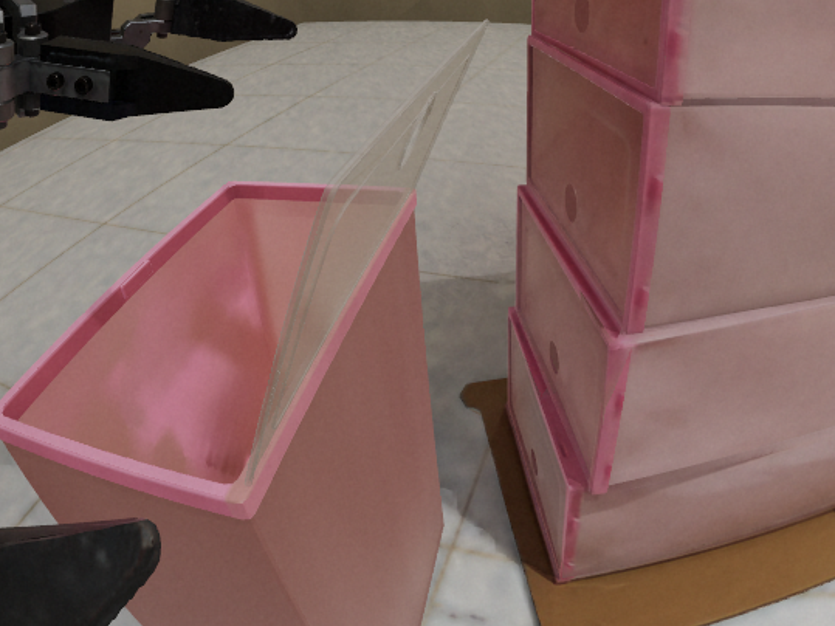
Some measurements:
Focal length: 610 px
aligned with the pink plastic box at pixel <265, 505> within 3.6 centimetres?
No

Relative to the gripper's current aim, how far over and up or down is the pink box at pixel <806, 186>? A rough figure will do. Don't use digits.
Right fifteen centimetres, up nine centimetres

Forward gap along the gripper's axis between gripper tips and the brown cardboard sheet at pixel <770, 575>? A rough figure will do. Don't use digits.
Thirty-three centimetres

